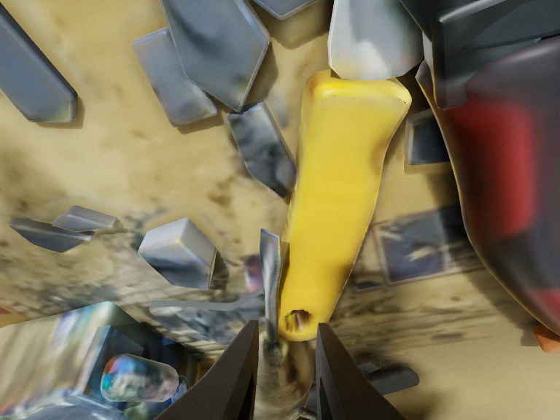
What is the direct line distance between the grey chip seen at (25,76) and the spot at pixel (171,130)?
3.1cm.
Camera-to-spot at pixel (90,289) range?
12.9cm.
Seen from the camera, which is farther off, the spot at pixel (265,146) or the spot at pixel (296,397)?
The spot at pixel (296,397).
Estimate the distance between the camera and the grey chip seen at (25,76).
7.1cm.
